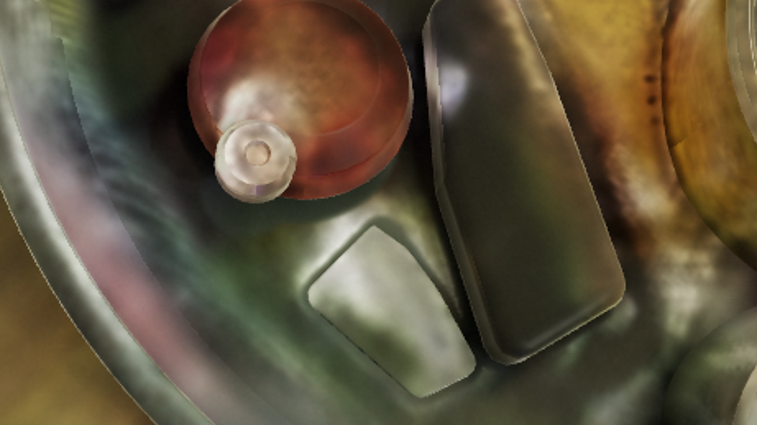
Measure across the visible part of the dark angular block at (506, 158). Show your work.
Real span ≈ 3.1 cm
Edges: (435, 185), (572, 135)
Apparent span = √((572 − 435)² + (185 − 135)²) = 146 px
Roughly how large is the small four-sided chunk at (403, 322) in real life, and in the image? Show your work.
Real span ≈ 3.5 cm
Edges: (338, 257), (459, 378)
Apparent span = √((459 − 338)² + (378 − 257)²) = 171 px
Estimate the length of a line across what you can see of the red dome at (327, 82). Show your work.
Real span ≈ 4.4 cm
Edges: (195, 126), (403, 57)
Apparent span = √((403 − 195)² + (126 − 57)²) = 219 px
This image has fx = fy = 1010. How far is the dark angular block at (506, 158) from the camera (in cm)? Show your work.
Depth = focal length × real span / apparent span = 1010 × 3.1 / 146 = 21.4 cm
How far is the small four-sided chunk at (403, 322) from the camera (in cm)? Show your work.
Depth = focal length × real span / apparent span = 1010 × 3.5 / 171 = 20.7 cm
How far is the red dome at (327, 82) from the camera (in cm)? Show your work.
Depth = focal length × real span / apparent span = 1010 × 4.4 / 219 = 20.3 cm
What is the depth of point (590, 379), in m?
0.210
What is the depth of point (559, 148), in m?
0.212
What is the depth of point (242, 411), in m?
0.181
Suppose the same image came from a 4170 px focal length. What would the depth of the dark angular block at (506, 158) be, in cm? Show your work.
Depth = focal length × real span / apparent span = 4170 × 3.1 / 146 = 88.5 cm
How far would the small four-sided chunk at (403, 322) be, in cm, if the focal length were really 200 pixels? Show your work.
Depth = focal length × real span / apparent span = 200 × 3.5 / 171 = 4.1 cm
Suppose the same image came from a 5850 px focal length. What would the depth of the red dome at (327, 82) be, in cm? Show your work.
Depth = focal length × real span / apparent span = 5850 × 4.4 / 219 = 117.5 cm
